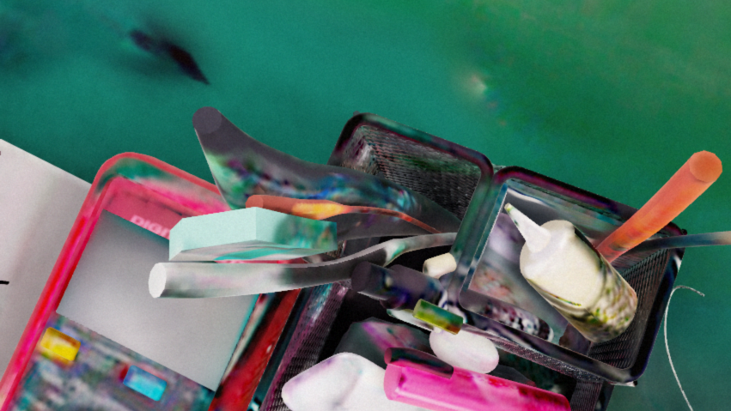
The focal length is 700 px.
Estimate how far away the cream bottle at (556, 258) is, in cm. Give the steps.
Real size ≈ 5.2 cm
Edges: (504, 206), (626, 328)
Size in the image = √((626 − 504)² + (328 − 206)²) = 173 px
Distance from the camera = focal length × real size / size in the image = 700 × 5.2 / 173 = 21.0 cm
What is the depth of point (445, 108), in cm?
30.3
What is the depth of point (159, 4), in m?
0.320
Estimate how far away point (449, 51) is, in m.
0.309
